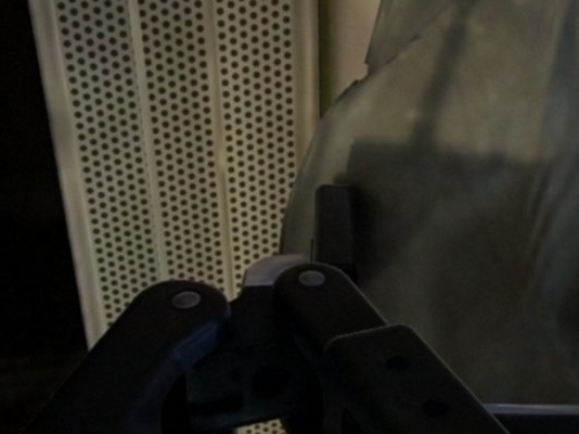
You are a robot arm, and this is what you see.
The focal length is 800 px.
**Question:** Guess how far the spot at 40,227 is from the lens.
**Answer:** about 101.6 cm

**Question:** Guess how far the spot at 214,73 is from the lens.
**Answer:** about 34.1 cm

**Question:** Guess how far the spot at 532,73 is from the lens.
**Answer:** about 13.4 cm

**Question:** Guess how far the spot at 236,206 is from the lens.
**Answer:** about 37.0 cm

